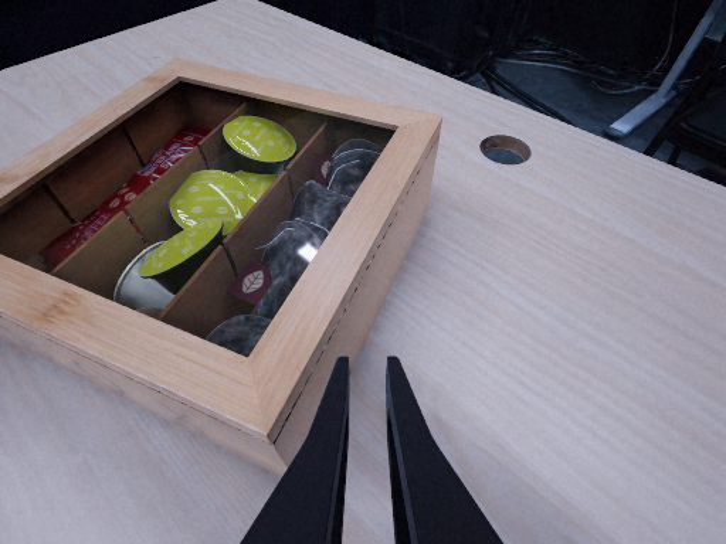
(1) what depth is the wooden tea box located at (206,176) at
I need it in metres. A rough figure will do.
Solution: Approximately 0.24 metres
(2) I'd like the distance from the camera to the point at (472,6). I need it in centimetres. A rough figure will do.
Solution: Approximately 148 centimetres
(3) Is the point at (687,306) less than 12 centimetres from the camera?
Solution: No
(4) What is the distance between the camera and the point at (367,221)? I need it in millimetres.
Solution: Approximately 211 millimetres
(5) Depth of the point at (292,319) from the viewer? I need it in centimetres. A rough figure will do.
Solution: Approximately 17 centimetres
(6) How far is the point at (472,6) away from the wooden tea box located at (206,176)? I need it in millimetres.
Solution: Approximately 1630 millimetres
